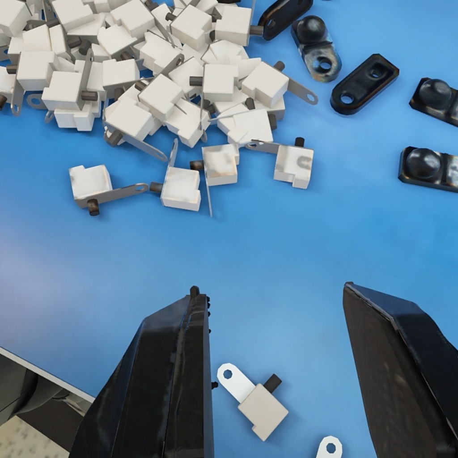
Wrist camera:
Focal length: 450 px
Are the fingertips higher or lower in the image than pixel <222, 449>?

The fingertips are higher in the image.

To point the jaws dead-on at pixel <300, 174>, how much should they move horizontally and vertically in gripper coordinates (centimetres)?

The sideways and vertical offset from the gripper's axis to pixel <300, 174> is 2.8 cm to the right and 1.5 cm down.

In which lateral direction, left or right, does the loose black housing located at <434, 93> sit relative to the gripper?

From what I can see, right.

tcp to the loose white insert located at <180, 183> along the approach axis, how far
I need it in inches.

The loose white insert located at <180, 183> is 5.0 in ahead.

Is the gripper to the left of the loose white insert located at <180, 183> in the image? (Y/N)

N

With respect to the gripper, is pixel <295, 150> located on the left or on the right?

right

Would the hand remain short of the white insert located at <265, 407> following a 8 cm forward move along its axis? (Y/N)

N

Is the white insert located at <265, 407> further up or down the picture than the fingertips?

The white insert located at <265, 407> is further down in the picture.

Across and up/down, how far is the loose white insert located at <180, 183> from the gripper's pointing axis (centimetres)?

To center the loose white insert located at <180, 183> on the tool axis, the gripper moves 3.3 cm to the left and 1.8 cm down.

